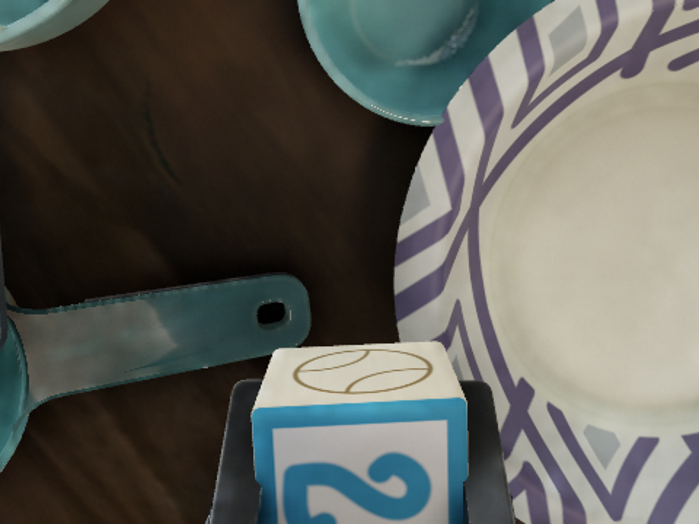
Input: Which one's further back, pixel (175, 29) or pixel (338, 414)?
A) pixel (338, 414) B) pixel (175, 29)
Output: B
Input: Pixel (197, 131) or pixel (255, 425), which one's closer?
A) pixel (197, 131) B) pixel (255, 425)
Output: B
Input: what is distance between pixel (427, 338) and pixel (581, 478)
A) 3.5 centimetres B) 5.9 centimetres
Output: B
